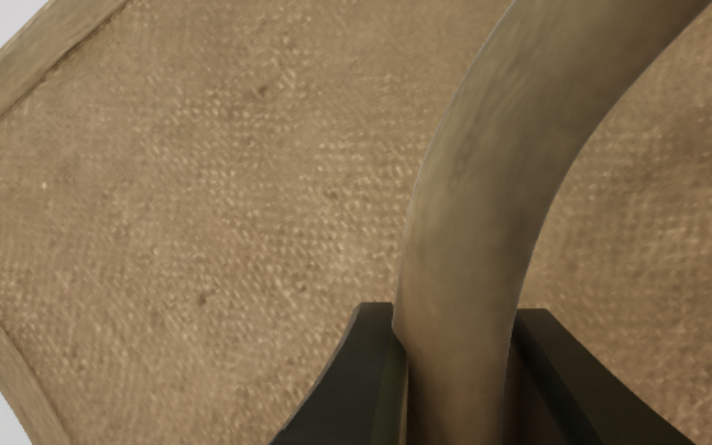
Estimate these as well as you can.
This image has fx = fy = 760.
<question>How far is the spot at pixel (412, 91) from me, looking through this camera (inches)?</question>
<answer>7.7in</answer>
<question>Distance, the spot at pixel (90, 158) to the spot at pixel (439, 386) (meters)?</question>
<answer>0.163m</answer>
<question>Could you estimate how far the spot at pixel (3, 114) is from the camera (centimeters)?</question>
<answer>21.8cm</answer>
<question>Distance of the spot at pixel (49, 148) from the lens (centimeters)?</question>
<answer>21.8cm</answer>
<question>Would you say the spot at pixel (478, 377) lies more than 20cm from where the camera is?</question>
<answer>no</answer>
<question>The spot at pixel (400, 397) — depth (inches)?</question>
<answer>2.9in</answer>
